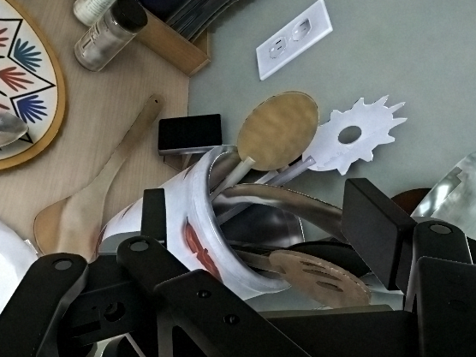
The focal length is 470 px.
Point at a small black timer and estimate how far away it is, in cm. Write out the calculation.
Pixel: (203, 128)
Endpoints: (157, 146), (223, 140)
Apparent span = sqrt((223 - 157)^2 + (146 - 140)^2) = 66 px
Actual span: about 9.0 cm
Depth = focal length * actual span / apparent span = 470 * 9.0 / 66 = 64.1 cm
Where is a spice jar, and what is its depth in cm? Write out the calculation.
Pixel: (110, 41)
Endpoints: (79, 64), (139, 3)
Apparent span = sqrt((139 - 79)^2 + (64 - 3)^2) = 86 px
Actual span: about 11.2 cm
Depth = focal length * actual span / apparent span = 470 * 11.2 / 86 = 61.2 cm
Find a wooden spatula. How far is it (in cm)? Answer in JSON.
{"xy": [65, 220], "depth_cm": 49.5}
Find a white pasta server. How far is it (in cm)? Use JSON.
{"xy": [374, 132], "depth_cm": 41.2}
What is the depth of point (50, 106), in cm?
53.9
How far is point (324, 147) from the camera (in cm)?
43.3
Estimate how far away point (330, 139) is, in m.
0.429
